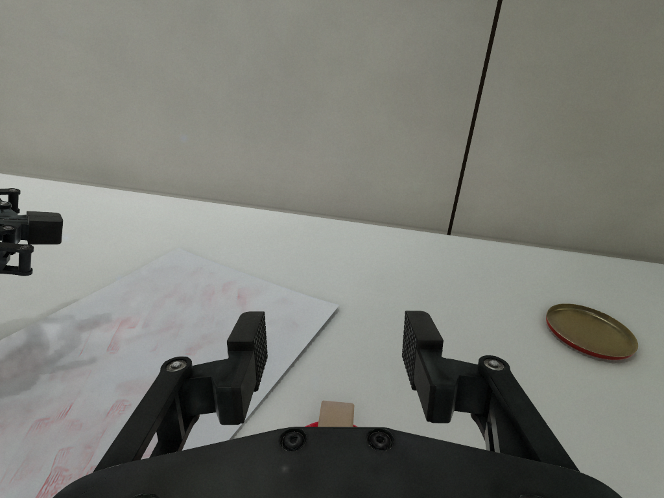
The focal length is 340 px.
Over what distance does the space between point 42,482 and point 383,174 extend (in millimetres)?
417

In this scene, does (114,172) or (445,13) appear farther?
(114,172)

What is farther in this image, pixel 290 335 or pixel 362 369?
pixel 290 335

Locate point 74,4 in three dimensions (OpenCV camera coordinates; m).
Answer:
(-0.342, -0.325, 0.459)

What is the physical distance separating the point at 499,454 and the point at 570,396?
23.8 cm

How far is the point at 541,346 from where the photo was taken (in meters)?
0.285

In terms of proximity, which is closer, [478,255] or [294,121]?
[478,255]

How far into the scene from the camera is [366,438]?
64 mm

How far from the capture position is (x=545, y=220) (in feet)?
1.415

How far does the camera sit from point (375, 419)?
222mm

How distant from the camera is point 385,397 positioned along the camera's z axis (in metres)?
0.237

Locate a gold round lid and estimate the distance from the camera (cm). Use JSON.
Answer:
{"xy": [571, 319], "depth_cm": 31.6}

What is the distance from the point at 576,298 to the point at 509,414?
34.0 centimetres

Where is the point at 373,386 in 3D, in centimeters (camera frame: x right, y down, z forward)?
(2.9, 9.8, 24.5)

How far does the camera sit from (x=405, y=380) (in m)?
0.250

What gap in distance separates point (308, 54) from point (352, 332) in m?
0.330

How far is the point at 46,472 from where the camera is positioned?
0.186m

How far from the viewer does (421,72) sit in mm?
392
